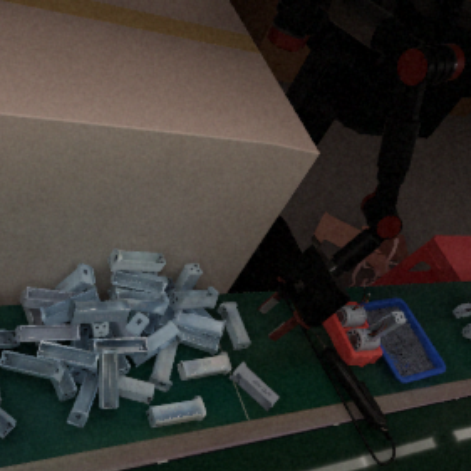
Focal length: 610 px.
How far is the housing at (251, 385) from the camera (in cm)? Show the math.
Real span ≈ 10.2 cm
Endpoints: (236, 370), (271, 405)
Span in pixels = √((271 - 236)² + (405 - 370)²) = 49 px
Distance from the camera = focal length · real span / span in pixels = 610 · 10.2 / 49 = 127.0 cm
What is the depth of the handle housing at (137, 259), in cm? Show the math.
Real span ≈ 10.7 cm
Endpoints: (107, 259), (163, 259)
Span in pixels = 163 - 107 = 56 px
Distance from the camera = focal length · real span / span in pixels = 610 · 10.7 / 56 = 116.6 cm
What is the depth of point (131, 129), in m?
0.90
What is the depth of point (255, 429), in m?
1.17
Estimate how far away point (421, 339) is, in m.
1.53
